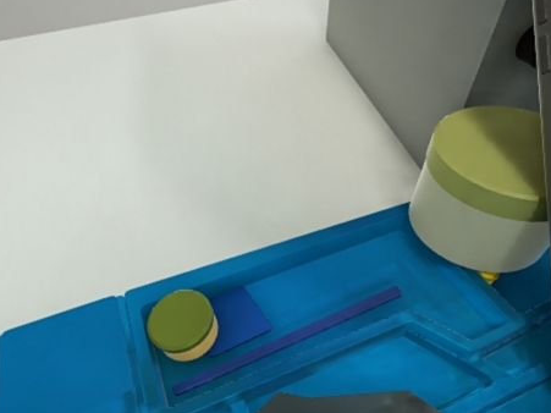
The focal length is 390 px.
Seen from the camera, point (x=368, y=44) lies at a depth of 25 cm.
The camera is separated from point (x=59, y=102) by 27 cm.
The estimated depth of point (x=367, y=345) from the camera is 13 cm.
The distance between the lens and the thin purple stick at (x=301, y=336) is 14 cm.
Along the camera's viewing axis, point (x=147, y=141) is 23 cm out.
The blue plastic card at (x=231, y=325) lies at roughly 14 cm from the camera.
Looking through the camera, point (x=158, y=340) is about 12 cm away.
